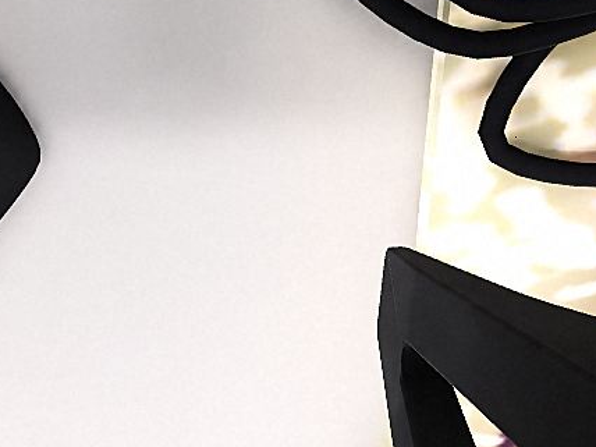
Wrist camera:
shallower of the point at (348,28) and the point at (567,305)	point at (348,28)
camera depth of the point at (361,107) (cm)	18.6
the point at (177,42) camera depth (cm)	17.4
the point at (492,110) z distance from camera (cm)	17.5
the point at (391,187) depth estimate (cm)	19.7
